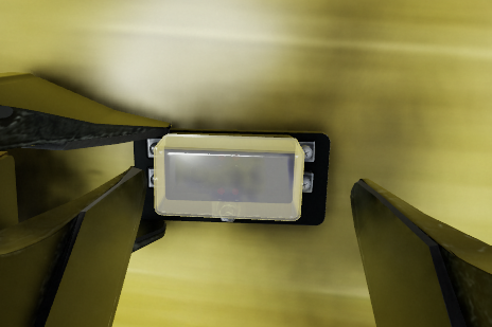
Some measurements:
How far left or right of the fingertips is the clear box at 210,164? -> It comes to 0.015 meters left.
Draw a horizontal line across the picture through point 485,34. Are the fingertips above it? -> No.
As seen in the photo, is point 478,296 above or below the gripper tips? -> In the photo, point 478,296 is below the gripper tips.
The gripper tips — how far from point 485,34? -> I estimate 0.136 meters.
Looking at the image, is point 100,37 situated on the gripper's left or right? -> That's left.
